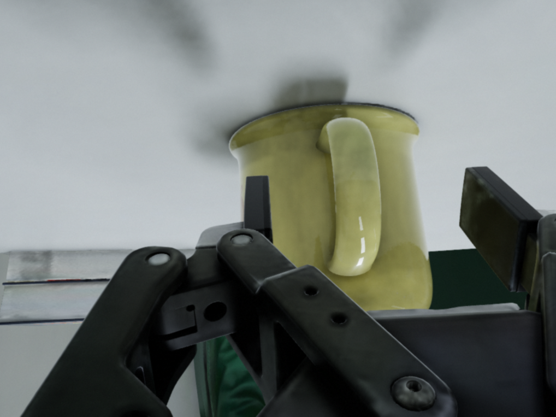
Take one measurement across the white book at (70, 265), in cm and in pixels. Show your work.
Physical size ≈ 3.2 cm
Endpoints: (70, 250), (70, 280)
Size in pixels = 280 - 250 = 30 px
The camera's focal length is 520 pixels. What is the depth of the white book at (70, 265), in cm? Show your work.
Distance = focal length × physical size / size in pixels = 520 × 3.2 / 30 = 55.5 cm
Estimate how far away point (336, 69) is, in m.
0.195
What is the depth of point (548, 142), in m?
0.296
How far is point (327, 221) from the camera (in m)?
0.213
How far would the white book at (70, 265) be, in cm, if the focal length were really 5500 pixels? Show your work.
Distance = focal length × physical size / size in pixels = 5500 × 3.2 / 30 = 586.7 cm
